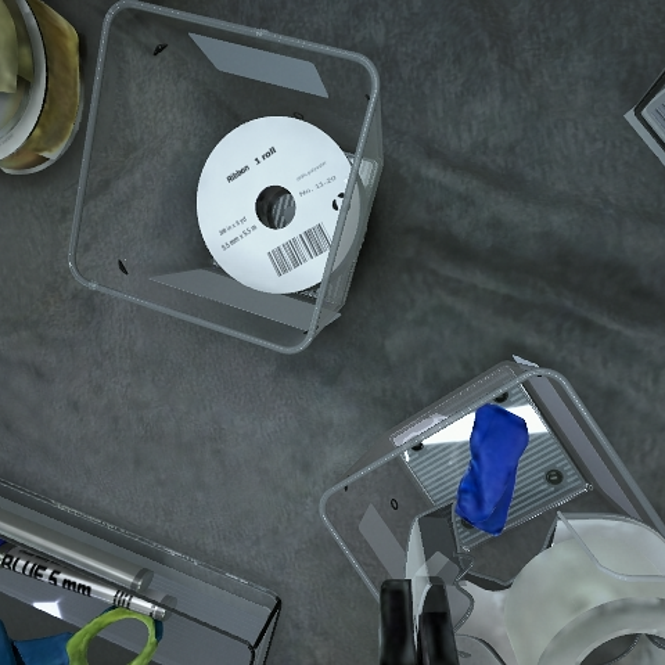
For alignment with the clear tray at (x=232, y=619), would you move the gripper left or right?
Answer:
left
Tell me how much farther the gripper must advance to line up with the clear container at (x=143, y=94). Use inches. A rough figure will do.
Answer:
4
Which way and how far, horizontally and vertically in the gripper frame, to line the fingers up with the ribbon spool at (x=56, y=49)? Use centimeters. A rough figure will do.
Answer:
left: 18; up: 19
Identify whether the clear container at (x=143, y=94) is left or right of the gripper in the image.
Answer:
left
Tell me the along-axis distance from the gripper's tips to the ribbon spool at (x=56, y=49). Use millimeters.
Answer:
154
